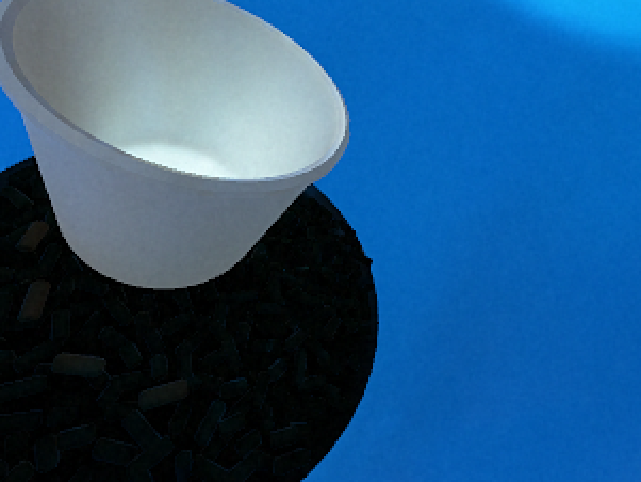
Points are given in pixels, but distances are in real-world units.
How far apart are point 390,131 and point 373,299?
0.239ft

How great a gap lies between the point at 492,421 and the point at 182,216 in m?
0.069

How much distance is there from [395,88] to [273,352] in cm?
11.1

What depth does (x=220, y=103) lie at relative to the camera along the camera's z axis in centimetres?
13.7

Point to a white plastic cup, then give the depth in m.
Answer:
(167, 199), 0.074 m

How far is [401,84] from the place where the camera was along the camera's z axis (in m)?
0.138

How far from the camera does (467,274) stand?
0.113 m

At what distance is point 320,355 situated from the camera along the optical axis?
0.130 m

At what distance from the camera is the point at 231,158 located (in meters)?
0.153

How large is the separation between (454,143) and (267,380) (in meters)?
0.102

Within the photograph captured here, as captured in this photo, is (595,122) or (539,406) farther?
(595,122)

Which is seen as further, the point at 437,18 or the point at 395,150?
the point at 395,150

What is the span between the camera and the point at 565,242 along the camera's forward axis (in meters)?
0.080

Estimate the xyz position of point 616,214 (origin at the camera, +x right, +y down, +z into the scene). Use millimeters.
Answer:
(60, -6, 70)

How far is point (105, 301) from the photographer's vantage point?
0.392ft

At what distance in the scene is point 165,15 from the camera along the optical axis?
4.25 inches

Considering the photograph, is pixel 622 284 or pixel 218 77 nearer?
pixel 622 284

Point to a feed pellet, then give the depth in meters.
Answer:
[81,363], 0.101 meters

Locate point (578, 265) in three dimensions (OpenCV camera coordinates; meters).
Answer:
(0.053, 0.004, 0.073)
